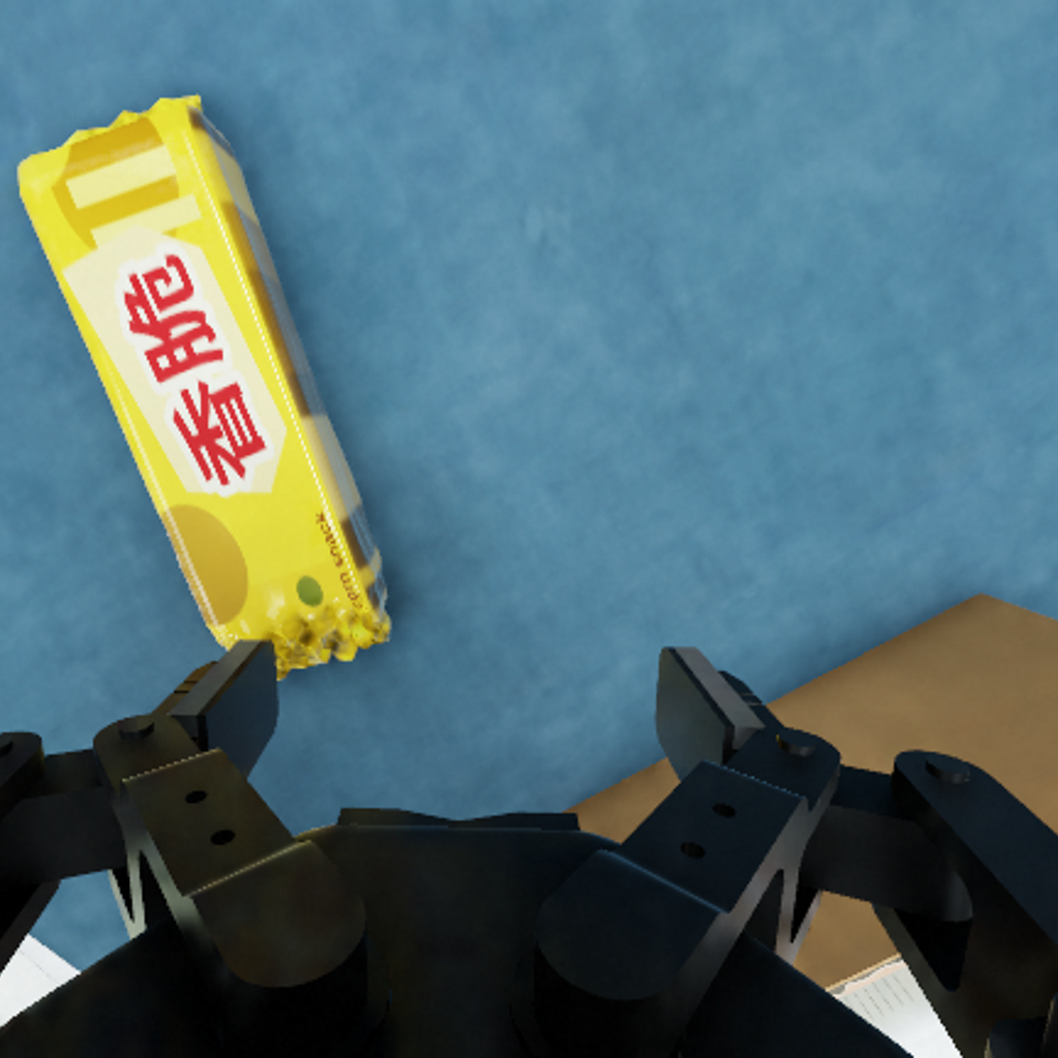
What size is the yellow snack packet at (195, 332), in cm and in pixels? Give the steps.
True span ≈ 17.8 cm
Opposite edges: (107, 127), (333, 653)
Span in the image = √((333 − 107)² + (653 − 127)²) = 572 px
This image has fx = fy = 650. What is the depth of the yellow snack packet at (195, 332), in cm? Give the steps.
Depth = focal length × true span / span in the image = 650 × 17.8 / 572 = 20.2 cm
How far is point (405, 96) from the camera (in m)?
0.225
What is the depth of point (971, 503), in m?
0.258
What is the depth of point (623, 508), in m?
0.256
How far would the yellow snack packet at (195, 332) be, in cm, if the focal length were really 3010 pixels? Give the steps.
Depth = focal length × true span / span in the image = 3010 × 17.8 / 572 = 93.7 cm
